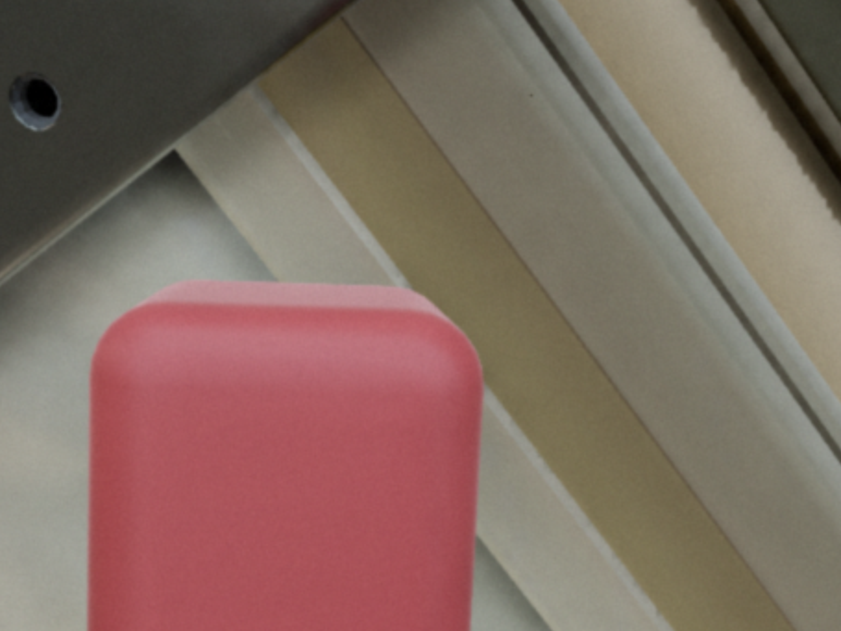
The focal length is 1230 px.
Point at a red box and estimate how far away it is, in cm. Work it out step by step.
Location: (230, 487)
Endpoints: (87, 548), (474, 554)
Apparent span = sqrt((474 - 87)**2 + (554 - 548)**2) = 387 px
Real span ~ 2.5 cm
Depth = focal length * real span / apparent span = 1230 * 2.5 / 387 = 7.9 cm
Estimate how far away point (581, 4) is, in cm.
24.4
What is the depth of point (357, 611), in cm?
7.8
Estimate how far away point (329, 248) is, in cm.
14.5
